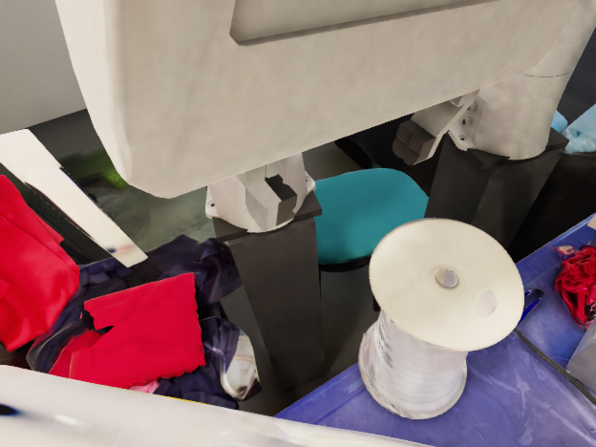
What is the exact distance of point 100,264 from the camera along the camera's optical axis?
2.858ft

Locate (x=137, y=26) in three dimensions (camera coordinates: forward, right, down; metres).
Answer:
(0.061, -0.027, -0.033)

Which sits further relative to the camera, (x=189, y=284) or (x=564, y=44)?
(x=189, y=284)

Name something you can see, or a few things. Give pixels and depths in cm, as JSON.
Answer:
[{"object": "white spool", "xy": [473, 306], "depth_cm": 27.2}, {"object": "red fabric", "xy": [169, 335], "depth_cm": 68.4}]

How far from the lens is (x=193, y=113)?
0.084 m

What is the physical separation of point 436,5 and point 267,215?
9.0 cm

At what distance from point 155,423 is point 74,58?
0.388 feet

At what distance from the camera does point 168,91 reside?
73mm

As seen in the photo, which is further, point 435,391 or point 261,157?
point 435,391

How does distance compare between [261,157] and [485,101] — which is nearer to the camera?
[261,157]

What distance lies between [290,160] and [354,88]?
425 millimetres

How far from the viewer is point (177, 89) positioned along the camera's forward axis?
0.075 metres

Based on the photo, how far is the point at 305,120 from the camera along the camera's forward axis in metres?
0.107

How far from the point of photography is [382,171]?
43.28 inches

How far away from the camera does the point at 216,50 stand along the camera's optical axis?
0.254 ft

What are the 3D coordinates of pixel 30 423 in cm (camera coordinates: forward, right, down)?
(12.3, -9.1, 6.8)

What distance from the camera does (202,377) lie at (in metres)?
0.665

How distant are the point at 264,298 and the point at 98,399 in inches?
22.20
